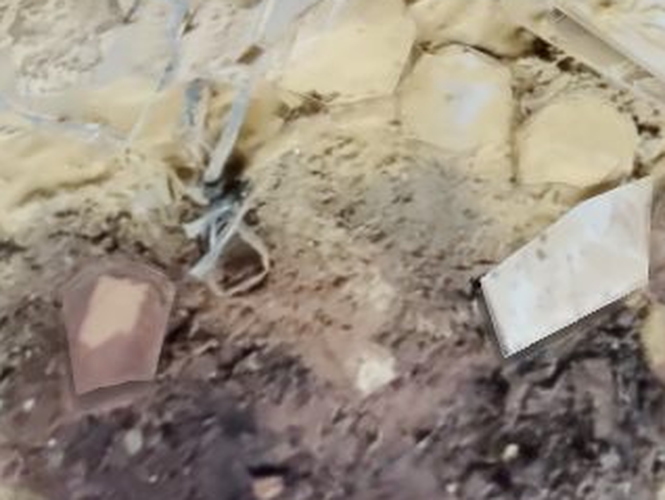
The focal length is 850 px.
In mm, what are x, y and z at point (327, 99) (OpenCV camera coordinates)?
(-4, -122, 689)

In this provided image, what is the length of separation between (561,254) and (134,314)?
312 mm

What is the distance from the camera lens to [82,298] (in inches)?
25.79

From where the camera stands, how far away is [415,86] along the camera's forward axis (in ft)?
2.253

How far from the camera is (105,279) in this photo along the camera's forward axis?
654 millimetres

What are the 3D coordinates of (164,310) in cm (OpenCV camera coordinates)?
(-12.0, 4.3, 64.2)

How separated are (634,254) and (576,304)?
6.1 cm

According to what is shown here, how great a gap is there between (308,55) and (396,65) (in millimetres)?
72

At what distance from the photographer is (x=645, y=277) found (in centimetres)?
61.3

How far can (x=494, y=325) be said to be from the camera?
61.5cm

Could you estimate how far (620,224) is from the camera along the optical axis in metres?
0.623

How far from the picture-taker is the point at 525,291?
61.1cm

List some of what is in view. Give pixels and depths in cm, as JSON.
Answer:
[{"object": "flat yellow stone", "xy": [360, 63], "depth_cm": 68.8}, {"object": "round stone", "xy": [456, 105], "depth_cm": 67.0}, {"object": "whitish angular slab", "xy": [611, 247], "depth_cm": 61.9}]

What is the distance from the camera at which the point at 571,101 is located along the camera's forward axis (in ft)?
2.192

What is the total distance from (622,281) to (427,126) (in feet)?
0.636
